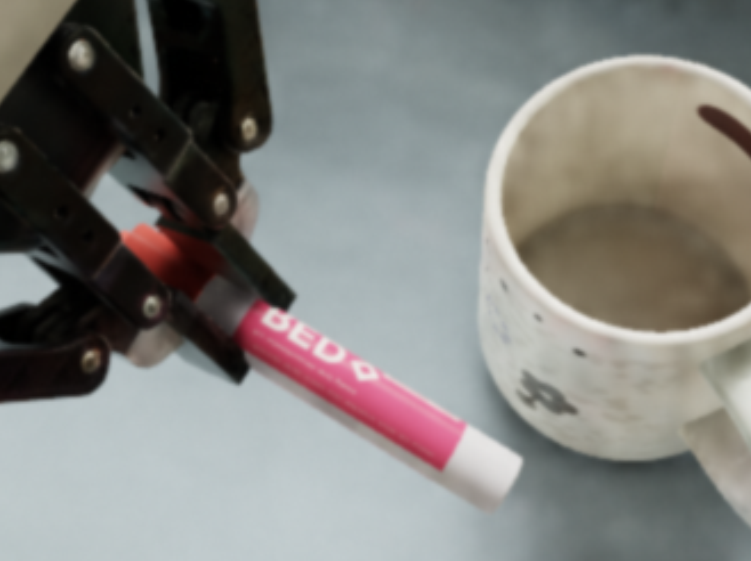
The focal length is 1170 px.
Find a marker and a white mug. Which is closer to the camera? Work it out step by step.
Marker: pixel (455, 452), depth ≈ 29.0 cm
White mug: pixel (617, 322), depth ≈ 40.6 cm
Depths: 29.0 < 40.6
Closer: marker
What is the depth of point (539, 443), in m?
0.394
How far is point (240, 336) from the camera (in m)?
0.296
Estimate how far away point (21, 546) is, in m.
0.393
